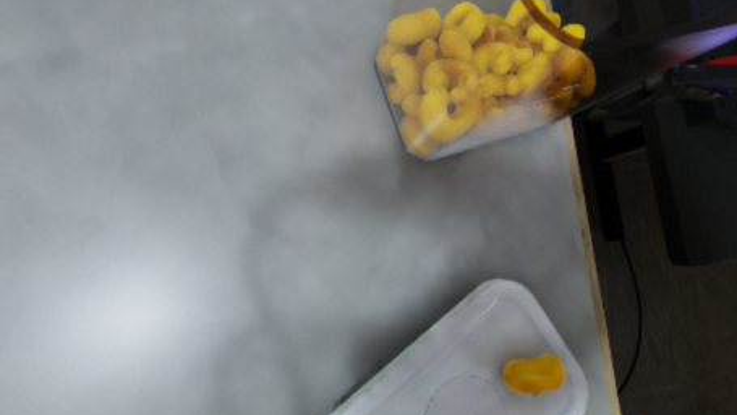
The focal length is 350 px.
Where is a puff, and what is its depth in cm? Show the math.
Location: (532, 378)
Endpoints: (505, 382), (565, 369)
Size in the image = sqrt((565 - 505)**2 + (382 - 369)**2) = 61 px
Physical size ~ 3.3 cm
Distance from the camera = focal length * physical size / size in the image = 350 * 3.3 / 61 = 18.9 cm
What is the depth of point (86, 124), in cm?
19.4
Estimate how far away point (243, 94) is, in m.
0.221
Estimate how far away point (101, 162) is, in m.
0.193
